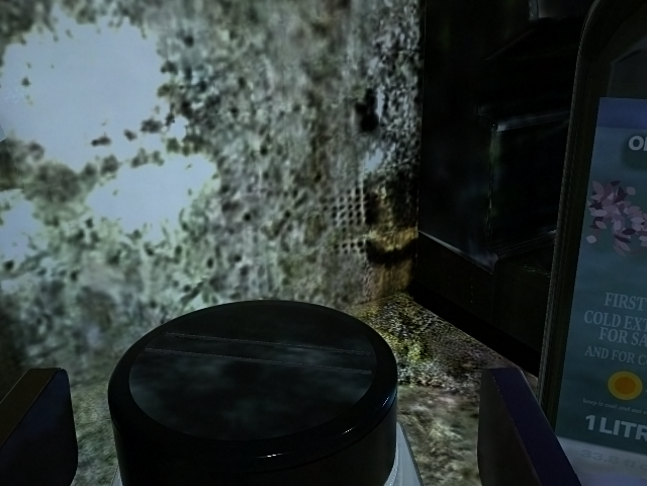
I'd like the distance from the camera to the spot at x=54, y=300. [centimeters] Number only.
38.7
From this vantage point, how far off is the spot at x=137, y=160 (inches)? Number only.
15.2
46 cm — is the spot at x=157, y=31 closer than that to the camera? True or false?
True
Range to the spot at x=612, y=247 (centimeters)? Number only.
24.7
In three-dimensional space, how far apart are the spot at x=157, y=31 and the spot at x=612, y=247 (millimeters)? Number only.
258
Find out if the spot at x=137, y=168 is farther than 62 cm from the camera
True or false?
False
